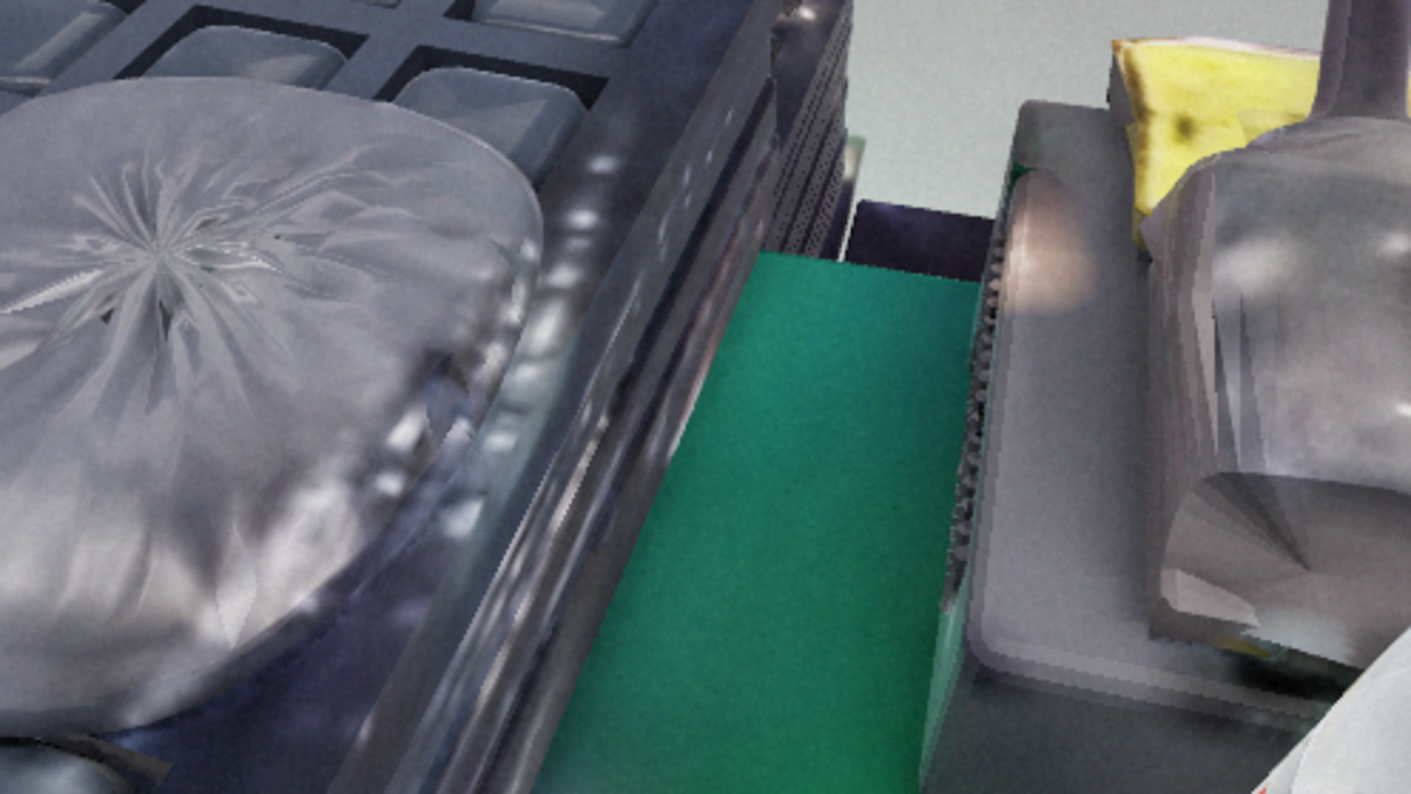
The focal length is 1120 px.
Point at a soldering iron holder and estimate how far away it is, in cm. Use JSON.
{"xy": [1310, 485], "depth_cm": 17.6}
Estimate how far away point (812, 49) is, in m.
0.663
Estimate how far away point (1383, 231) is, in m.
0.190
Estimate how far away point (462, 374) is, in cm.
21.9
